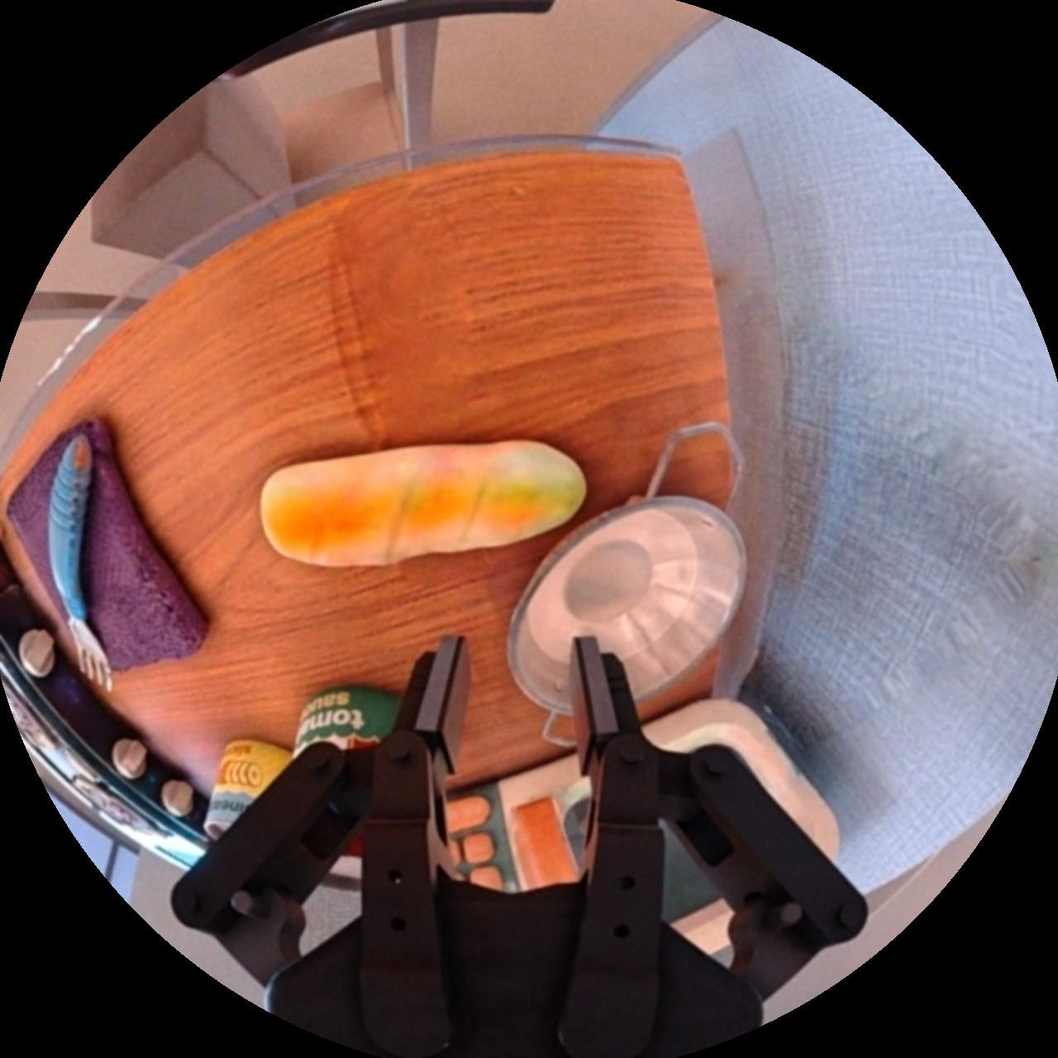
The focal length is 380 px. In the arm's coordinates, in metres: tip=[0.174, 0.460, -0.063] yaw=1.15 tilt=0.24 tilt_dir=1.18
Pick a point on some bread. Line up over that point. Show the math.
Bread: pixel (521, 476)
Spot straight below the gripper: (511, 648)
Error right in the image ≈ 0.005 m
Error up in the image ≈ 0.055 m
Image right, in the arm's axes = (cos(yaw), sin(yaw)) = (cos(1.15), sin(1.15)) = (0.408, 0.913)
Image up, in the arm's axes = (-sin(yaw), cos(yaw)) = (-0.913, 0.408)
Move = error right · image right + error up · image up = 0.005 · (0.408, 0.913) + 0.055 · (-0.913, 0.408) = (-0.048, 0.027) m
Goal = tip + move = (0.174, 0.460) + (-0.048, 0.027) = (0.126, 0.487) m
Length of the move = √((-0.048)² + 0.027²) = 0.055 m
Lined up to begin with (within 0.02 m)? 0.055 ≥ 0.02, so no
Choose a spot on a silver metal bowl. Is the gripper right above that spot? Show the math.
Silver metal bowl: pixel (669, 593)
Spot straight below the gripper: (511, 648)
Error right in the image ≈ 0.077 m
Error up in the image ≈ -0.009 m (measured parallel to the ground, though from here the point appears above the landing spot)
Image right, in the arm's axes = (cos(yaw), sin(yaw)) = (cos(1.15), sin(1.15)) = (0.408, 0.913)
Image up, in the arm's axes = (-sin(yaw), cos(yaw)) = (-0.913, 0.408)
Move = error right · image right + error up · image up = 0.077 · (0.408, 0.913) + (-0.009) · (-0.913, 0.408) = (0.040, 0.067) m
Goal = tip + move = (0.174, 0.460) + (0.040, 0.067) = (0.214, 0.527) m
Length of the move = √(0.040² + 0.067²) = 0.078 m
Lined up (within 0.02 m)? 0.078 ≥ 0.02, so no
